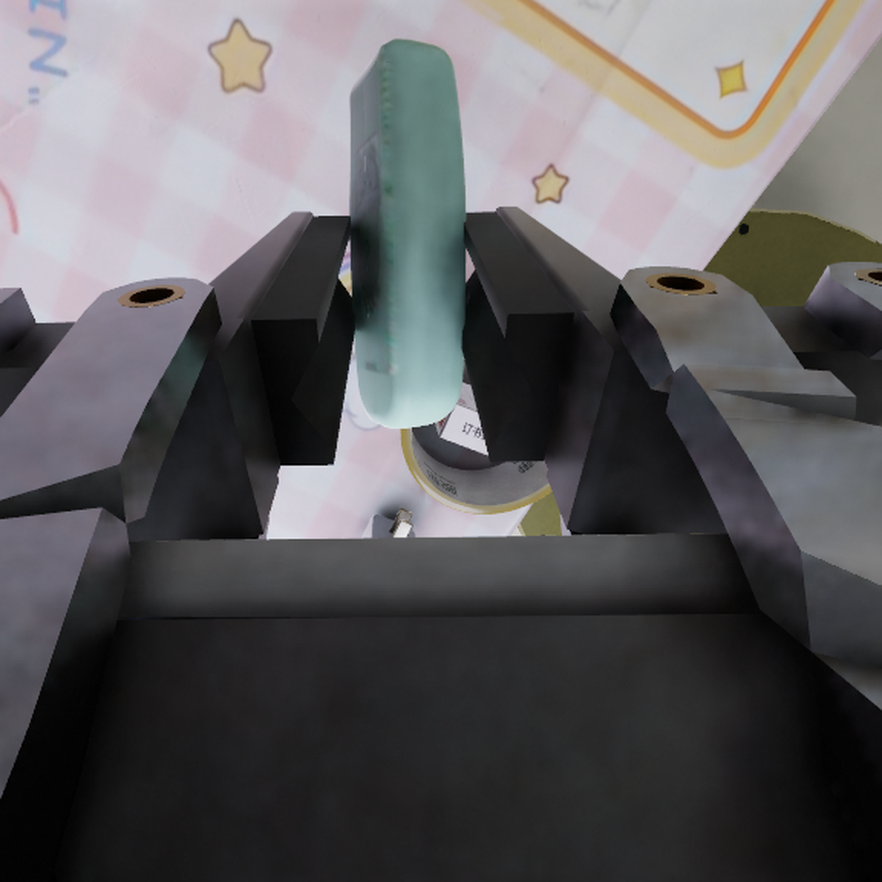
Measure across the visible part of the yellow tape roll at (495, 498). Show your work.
Real size ≈ 6.3 cm
Edges: (405, 461), (543, 497)
Size in pixels = sqrt((543 - 405)^2 + (497 - 461)^2) = 143 px
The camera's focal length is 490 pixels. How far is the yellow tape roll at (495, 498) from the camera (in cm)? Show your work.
Depth = focal length * real size / size in pixels = 490 * 6.3 / 143 = 21.6 cm
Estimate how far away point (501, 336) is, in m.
0.078
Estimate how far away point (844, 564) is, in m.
0.020
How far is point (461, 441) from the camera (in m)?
0.198
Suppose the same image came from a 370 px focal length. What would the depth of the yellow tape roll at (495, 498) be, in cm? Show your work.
Depth = focal length * real size / size in pixels = 370 * 6.3 / 143 = 16.3 cm
